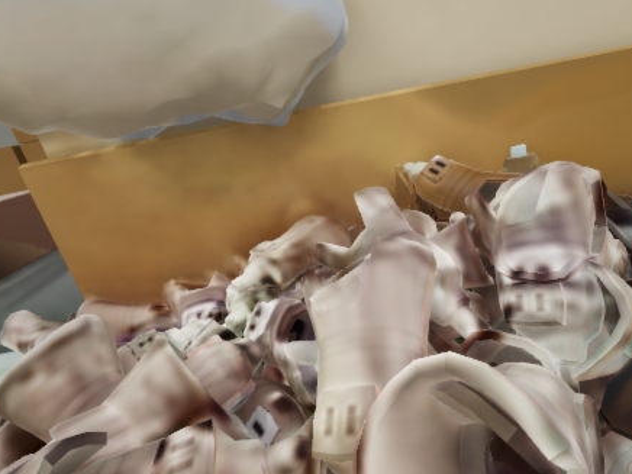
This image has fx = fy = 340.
> Find the distance between the spot at pixel (164,325) and the camera.
About 5.9in.
> Between the spot at pixel (367,181) and the spot at pixel (274,335), what's closest to the camera?
The spot at pixel (274,335).
> Depth reading at the spot at pixel (0,255)?
About 15.8in.
> From where this photo was taken, how far away is the spot at pixel (596,10)?
About 5.5in.
> How far does the spot at pixel (126,192) lie from the point of view of this shot?
About 5.6in.
> Please tell me the depth of the spot at pixel (215,239) as seen from the camera.
About 6.0in.
